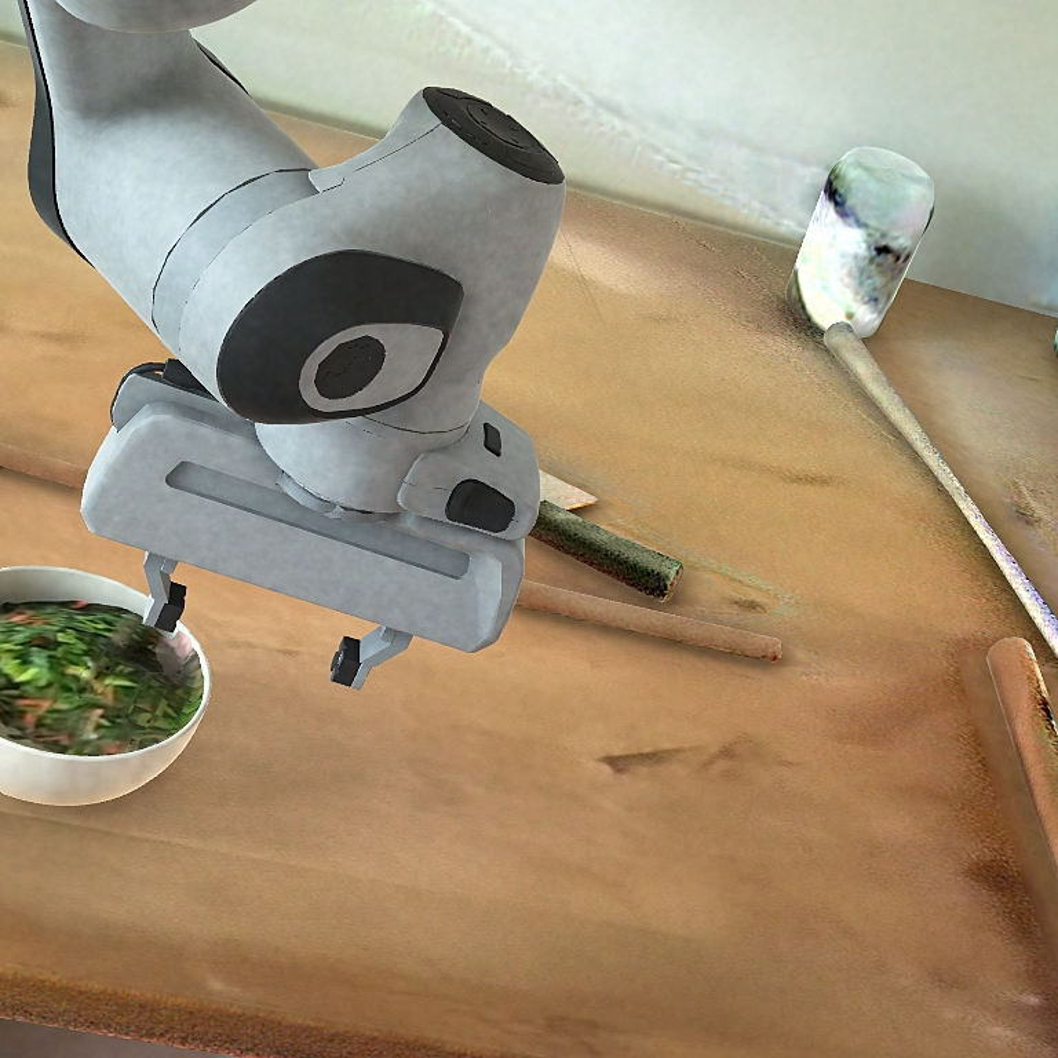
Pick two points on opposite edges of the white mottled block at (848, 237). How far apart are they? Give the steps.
Real size: about 7.8 cm
Edges: (810, 222), (910, 262)
Size in the image = sqrt((910 - 810)^2 + (262 - 222)^2) = 108 px
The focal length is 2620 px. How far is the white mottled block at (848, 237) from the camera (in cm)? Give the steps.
Distance from the camera = focal length * real size / size in the image = 2620 * 7.8 / 108 = 189.2 cm
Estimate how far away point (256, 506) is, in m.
1.17
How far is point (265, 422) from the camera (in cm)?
105.6
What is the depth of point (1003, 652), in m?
1.61
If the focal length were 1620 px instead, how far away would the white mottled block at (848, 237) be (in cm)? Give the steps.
Distance from the camera = focal length * real size / size in the image = 1620 * 7.8 / 108 = 117.0 cm
